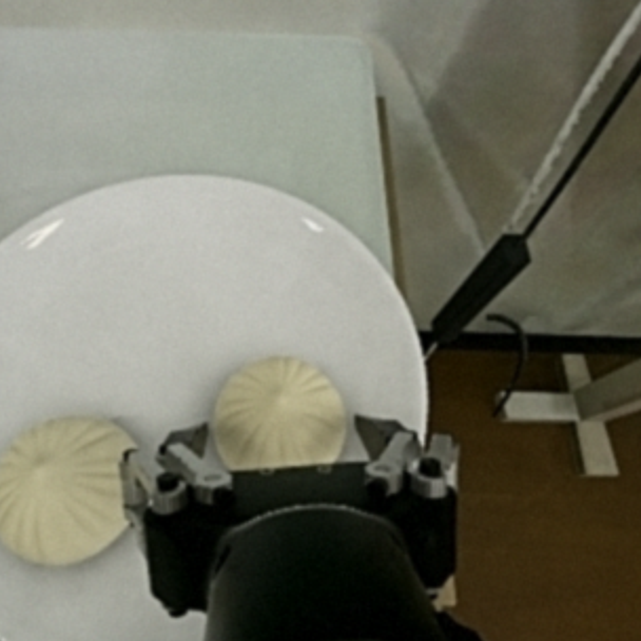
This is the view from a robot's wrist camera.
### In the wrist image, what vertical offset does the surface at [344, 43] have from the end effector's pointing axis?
12.8 inches up

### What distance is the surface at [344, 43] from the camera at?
16.4 inches

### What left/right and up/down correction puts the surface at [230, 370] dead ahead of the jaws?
1.2 inches to the left, 0.9 inches up

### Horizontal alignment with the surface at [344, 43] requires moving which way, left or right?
right

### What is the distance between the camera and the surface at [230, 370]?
10.6 inches

